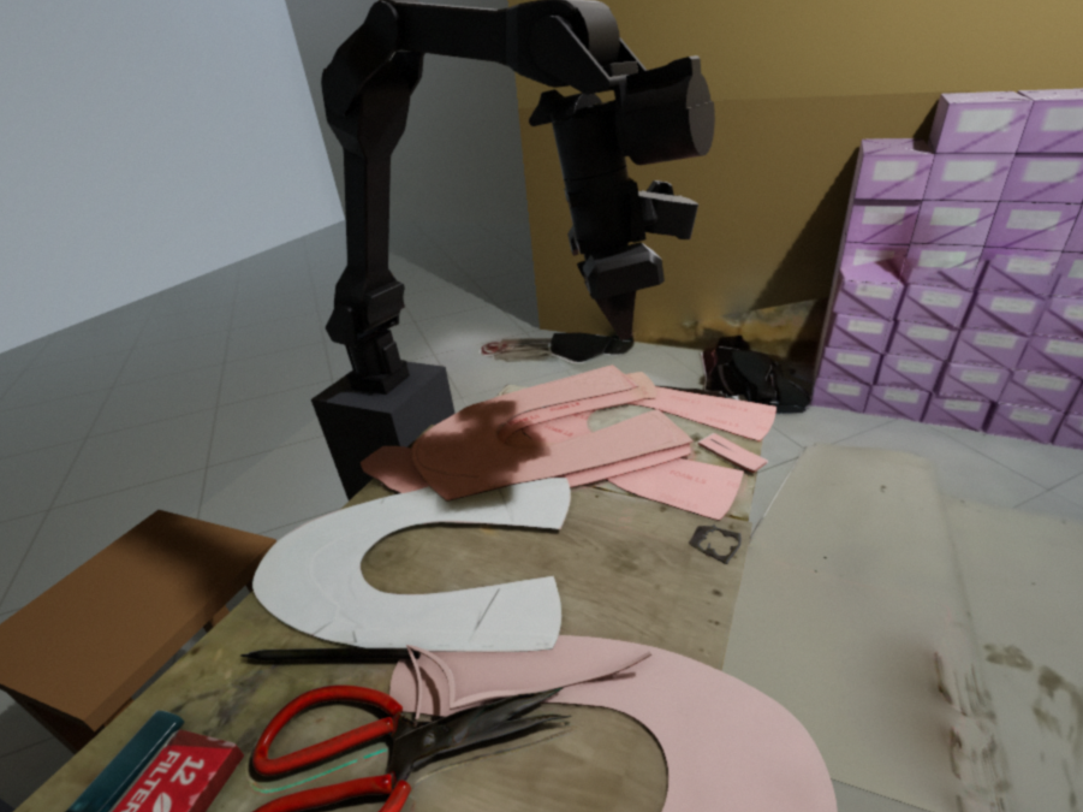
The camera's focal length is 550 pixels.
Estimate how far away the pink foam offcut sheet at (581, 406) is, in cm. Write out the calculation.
Actual span ≈ 19.8 cm
Edge pixels: (499, 433), (636, 389)
Span in pixels = √((636 − 499)² + (433 − 389)²) = 144 px
Distance = focal length × actual span ÷ span in pixels = 550 × 19.8 ÷ 144 = 75.6 cm
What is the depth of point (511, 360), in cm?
219.5
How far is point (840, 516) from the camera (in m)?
1.369
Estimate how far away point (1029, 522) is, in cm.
131.5
